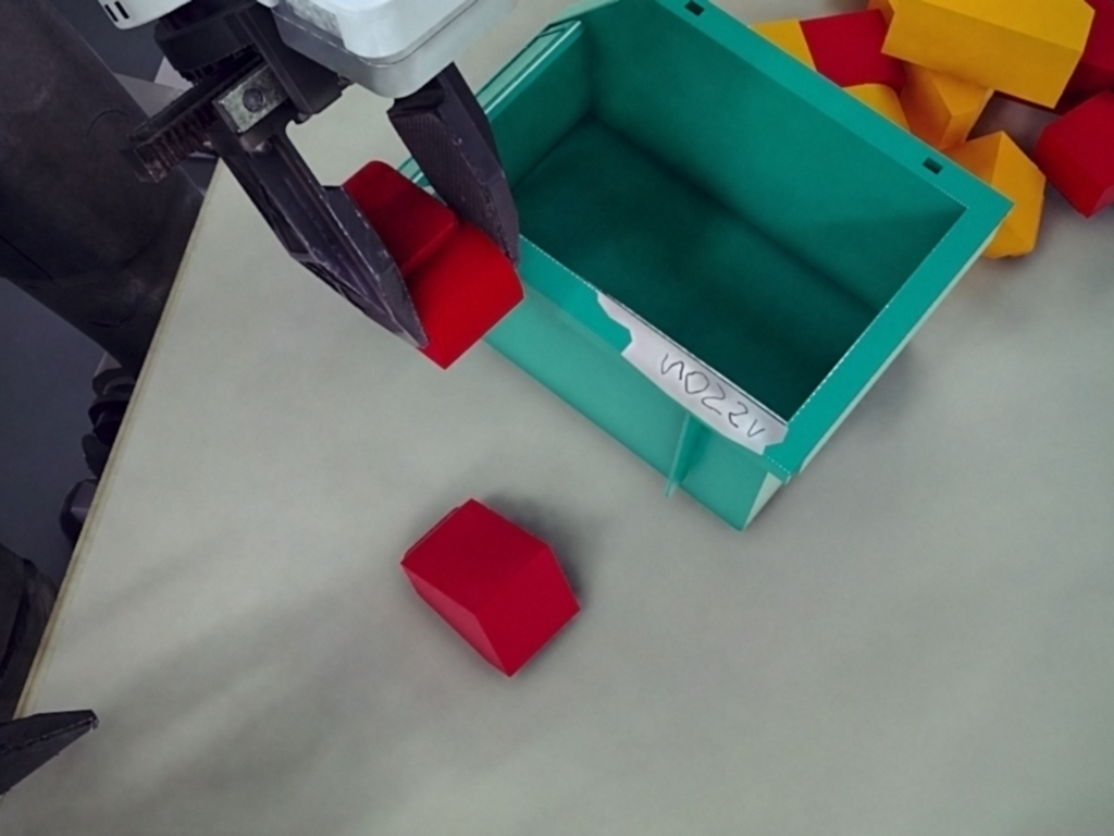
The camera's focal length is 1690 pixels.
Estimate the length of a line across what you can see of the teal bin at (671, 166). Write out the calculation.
Real size ≈ 13.3 cm
Edge pixels: (549, 390), (813, 69)
Apparent size = √((813 - 549)² + (390 - 69)²) = 416 px
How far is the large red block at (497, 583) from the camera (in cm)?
53.5
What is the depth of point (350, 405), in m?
0.565
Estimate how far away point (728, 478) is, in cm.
52.8
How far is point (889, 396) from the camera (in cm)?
57.7
